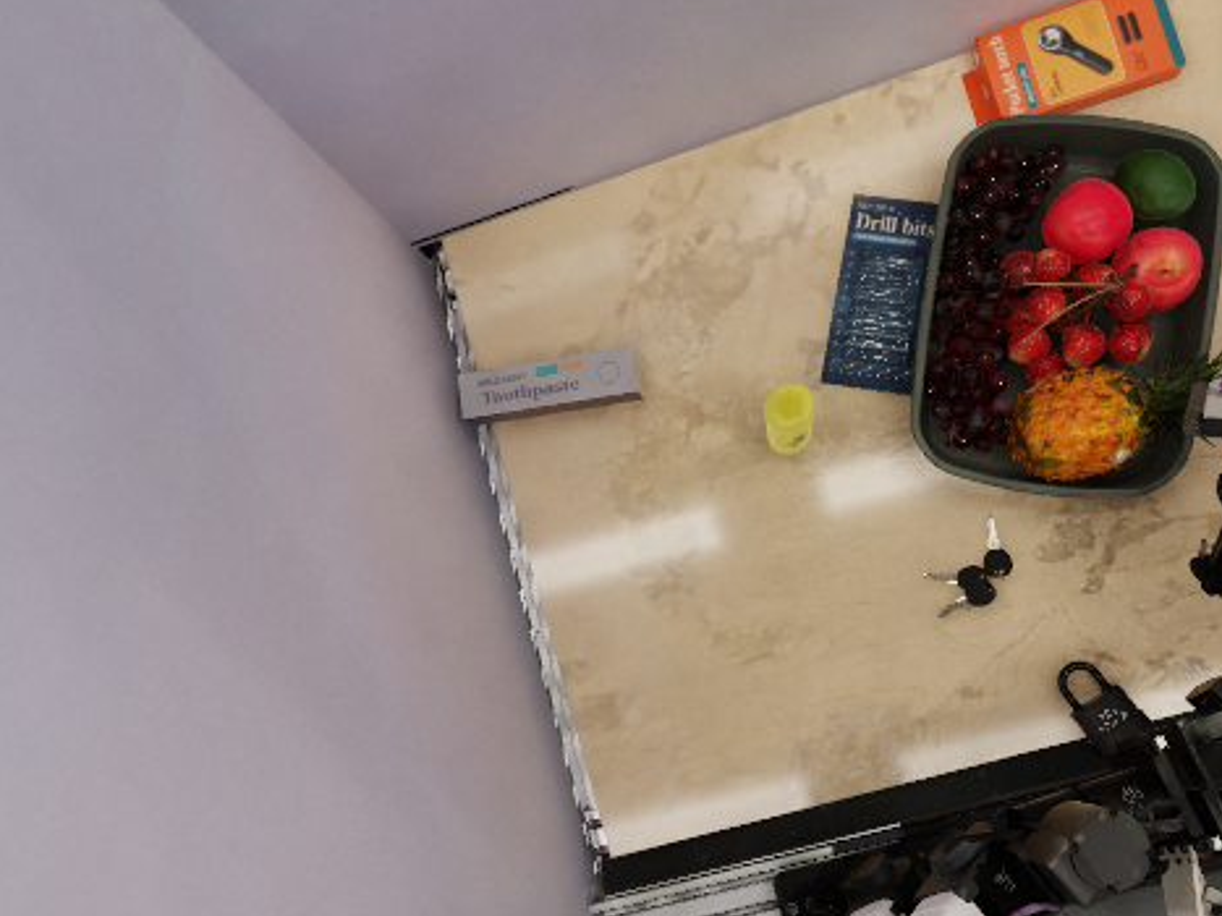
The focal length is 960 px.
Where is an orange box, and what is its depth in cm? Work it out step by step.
Pixel: (1066, 56)
Edge pixels: (1054, 10), (1086, 106)
Apparent size = sqrt((1086 - 1054)^2 + (106 - 10)^2) = 101 px
True size: about 10.0 cm
Depth = focal length * true size / apparent size = 960 * 10.0 / 101 = 95.0 cm
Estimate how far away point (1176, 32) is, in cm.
92.9
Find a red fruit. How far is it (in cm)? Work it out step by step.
Pixel: (1092, 229)
Edge pixels: (1055, 199), (1122, 243)
Apparent size = sqrt((1122 - 1055)^2 + (243 - 199)^2) = 80 px
True size: about 7.4 cm
Depth = focal length * true size / apparent size = 960 * 7.4 / 80 = 88.8 cm
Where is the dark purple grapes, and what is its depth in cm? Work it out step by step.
Pixel: (985, 181)
Edge pixels: (953, 444), (1016, 146)
Apparent size = sqrt((1016 - 953)^2 + (444 - 146)^2) = 305 px
True size: about 29.3 cm
Depth = focal length * true size / apparent size = 960 * 29.3 / 305 = 92.2 cm
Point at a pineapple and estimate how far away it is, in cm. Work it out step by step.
Pixel: (1110, 420)
Edge pixels: (1113, 369), (1127, 457)
Apparent size = sqrt((1127 - 1113)^2 + (457 - 369)^2) = 89 px
True size: about 8.1 cm
Depth = focal length * true size / apparent size = 960 * 8.1 / 89 = 87.4 cm
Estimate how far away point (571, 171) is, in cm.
100.6
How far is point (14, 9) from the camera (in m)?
0.482
